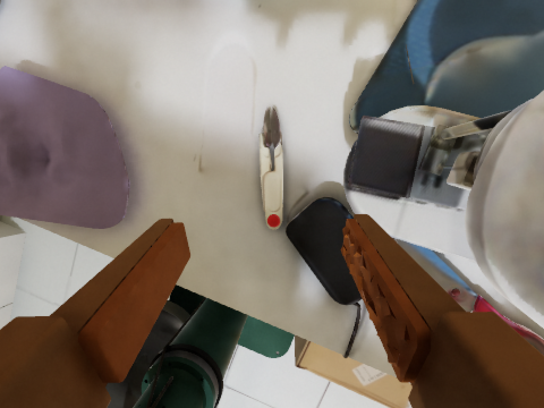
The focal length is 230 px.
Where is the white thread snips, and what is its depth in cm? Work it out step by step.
Location: (270, 197)
Endpoints: (269, 110), (274, 230)
Apparent size = sqrt((274 - 269)^2 + (230 - 110)^2) = 120 px
Actual size ≈ 11.4 cm
Depth = focal length * actual size / apparent size = 230 * 11.4 / 120 = 21.9 cm
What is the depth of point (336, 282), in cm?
20.2
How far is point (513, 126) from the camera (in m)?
0.051
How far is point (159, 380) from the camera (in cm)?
37.3
